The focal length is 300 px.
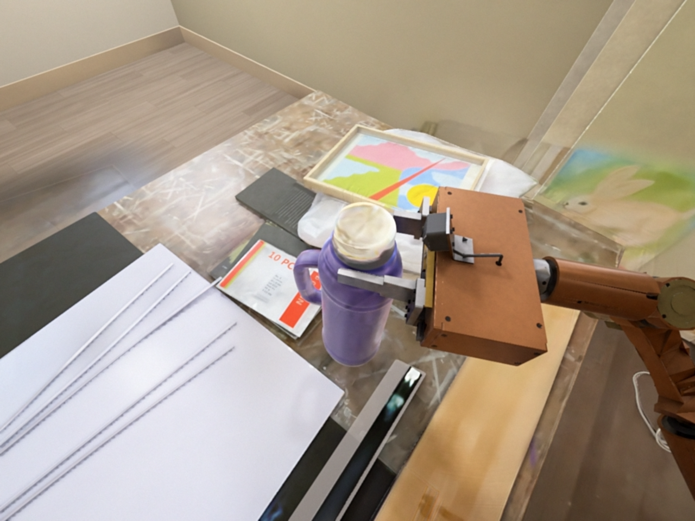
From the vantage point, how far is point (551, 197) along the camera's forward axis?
137.1 centimetres

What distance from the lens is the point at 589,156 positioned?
47.37 inches

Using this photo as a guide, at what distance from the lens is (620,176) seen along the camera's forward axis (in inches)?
46.50

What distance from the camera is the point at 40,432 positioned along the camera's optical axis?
46.0 centimetres

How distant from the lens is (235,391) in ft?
1.65

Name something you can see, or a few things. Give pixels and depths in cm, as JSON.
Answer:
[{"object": "long straightedge ruler", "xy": [354, 445], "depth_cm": 47.0}, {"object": "large white board", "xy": [251, 422], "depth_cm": 48.1}, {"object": "black table mat", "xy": [58, 258], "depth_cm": 62.9}, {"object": "thin white strip", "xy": [74, 355], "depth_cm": 52.0}]

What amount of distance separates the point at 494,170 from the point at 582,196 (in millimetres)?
905

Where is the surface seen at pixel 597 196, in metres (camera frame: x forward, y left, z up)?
(1.265, -1.053, 0.269)

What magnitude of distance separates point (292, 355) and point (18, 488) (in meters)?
0.41

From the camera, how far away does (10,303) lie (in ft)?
1.88

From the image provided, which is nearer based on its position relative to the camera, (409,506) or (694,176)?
(409,506)

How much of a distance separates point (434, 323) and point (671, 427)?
0.29m

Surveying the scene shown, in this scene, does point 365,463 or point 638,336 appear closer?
point 638,336

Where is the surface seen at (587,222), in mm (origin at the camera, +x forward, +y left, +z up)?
(1345, -1074, 169)

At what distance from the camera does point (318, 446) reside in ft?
1.54

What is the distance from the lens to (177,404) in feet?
1.61

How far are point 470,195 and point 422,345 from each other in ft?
0.51

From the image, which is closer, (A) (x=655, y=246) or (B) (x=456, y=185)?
(B) (x=456, y=185)
